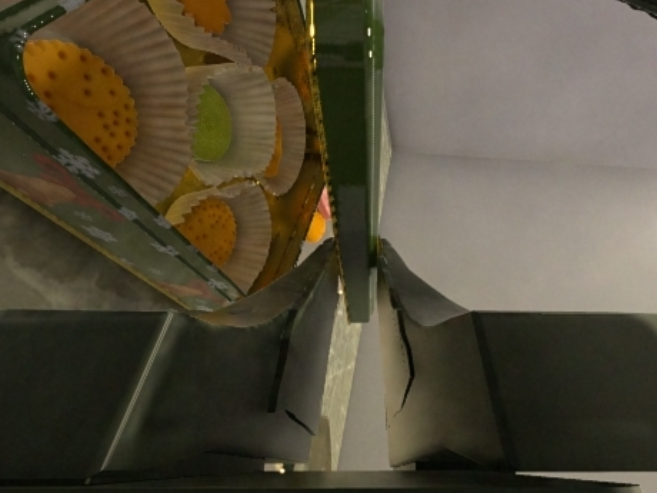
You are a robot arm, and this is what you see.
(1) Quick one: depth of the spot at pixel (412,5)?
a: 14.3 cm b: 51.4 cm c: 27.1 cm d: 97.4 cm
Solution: b: 51.4 cm
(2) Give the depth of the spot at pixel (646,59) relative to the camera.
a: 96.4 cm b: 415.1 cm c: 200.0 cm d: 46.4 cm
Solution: d: 46.4 cm
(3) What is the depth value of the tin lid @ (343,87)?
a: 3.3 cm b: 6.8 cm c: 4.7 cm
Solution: b: 6.8 cm
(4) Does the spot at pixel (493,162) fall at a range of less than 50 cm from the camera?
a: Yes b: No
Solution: b: No
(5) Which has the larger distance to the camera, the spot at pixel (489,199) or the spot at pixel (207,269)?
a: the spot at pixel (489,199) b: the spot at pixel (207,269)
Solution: a: the spot at pixel (489,199)
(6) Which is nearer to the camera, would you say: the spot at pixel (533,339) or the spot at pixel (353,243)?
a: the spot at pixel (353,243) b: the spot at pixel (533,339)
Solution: b: the spot at pixel (533,339)
